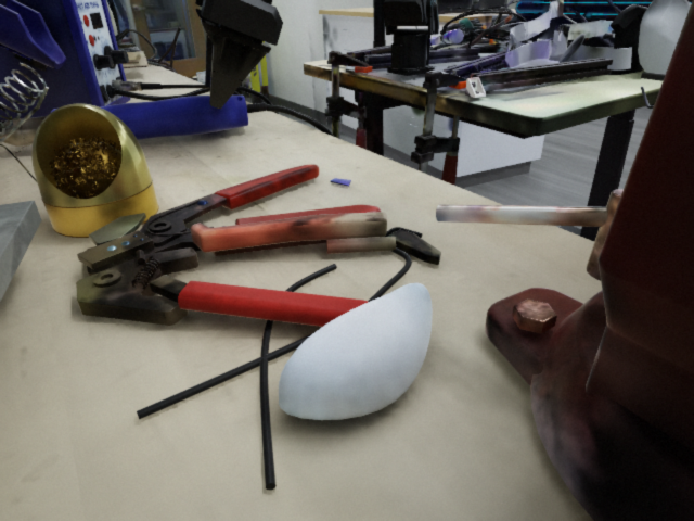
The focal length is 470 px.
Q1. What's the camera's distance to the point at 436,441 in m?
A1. about 0.154 m

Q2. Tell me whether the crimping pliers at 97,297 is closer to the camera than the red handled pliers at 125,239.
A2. yep

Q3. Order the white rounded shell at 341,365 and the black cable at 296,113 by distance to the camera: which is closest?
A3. the white rounded shell

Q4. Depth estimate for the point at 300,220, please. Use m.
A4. about 0.259 m

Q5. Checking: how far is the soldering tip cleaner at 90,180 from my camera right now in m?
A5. about 0.285 m

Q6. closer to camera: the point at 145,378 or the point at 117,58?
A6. the point at 145,378

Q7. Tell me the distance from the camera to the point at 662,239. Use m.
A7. about 0.096 m

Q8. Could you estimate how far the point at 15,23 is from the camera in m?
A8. about 0.452 m

